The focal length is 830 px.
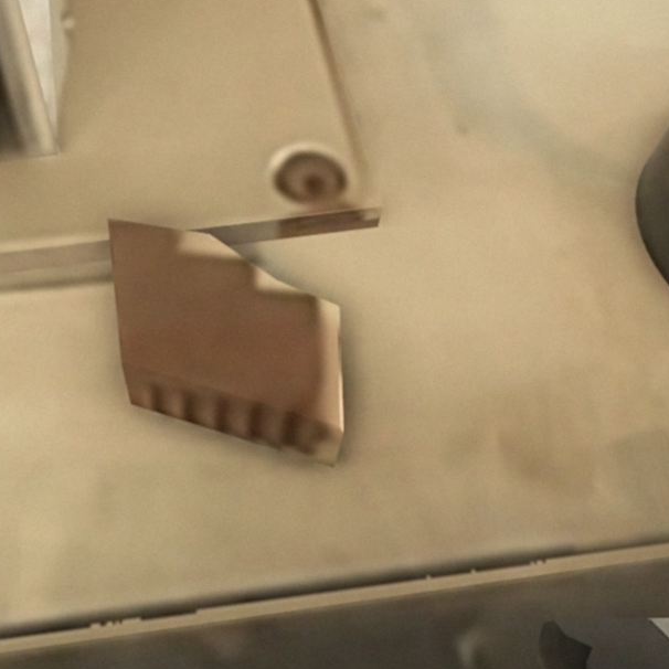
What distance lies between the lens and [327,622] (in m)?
0.129

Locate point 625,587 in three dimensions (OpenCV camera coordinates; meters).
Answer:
(0.044, 0.039, 0.138)

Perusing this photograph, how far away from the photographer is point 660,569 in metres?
0.140

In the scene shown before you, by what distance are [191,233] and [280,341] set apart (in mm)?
28

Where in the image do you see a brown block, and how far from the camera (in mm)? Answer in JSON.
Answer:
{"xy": [259, 386], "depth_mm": 136}

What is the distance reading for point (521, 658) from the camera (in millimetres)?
130

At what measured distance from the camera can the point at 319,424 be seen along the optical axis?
134mm

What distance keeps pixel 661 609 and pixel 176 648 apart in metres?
0.075

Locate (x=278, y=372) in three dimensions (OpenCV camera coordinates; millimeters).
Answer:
(-10, 6, 137)

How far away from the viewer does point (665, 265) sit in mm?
174

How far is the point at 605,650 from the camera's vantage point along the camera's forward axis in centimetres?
8.2

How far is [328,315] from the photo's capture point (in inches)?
5.67

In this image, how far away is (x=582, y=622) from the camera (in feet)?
0.285
